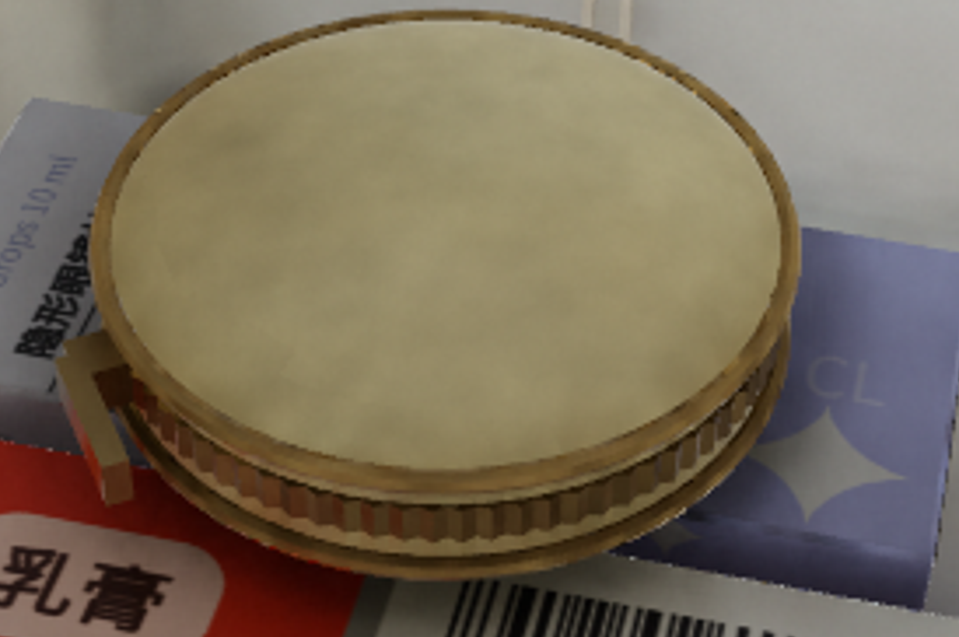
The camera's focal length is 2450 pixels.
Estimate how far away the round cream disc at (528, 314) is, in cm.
18.3
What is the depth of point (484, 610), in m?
0.18
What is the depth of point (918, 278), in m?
0.20
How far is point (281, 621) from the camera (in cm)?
17.5
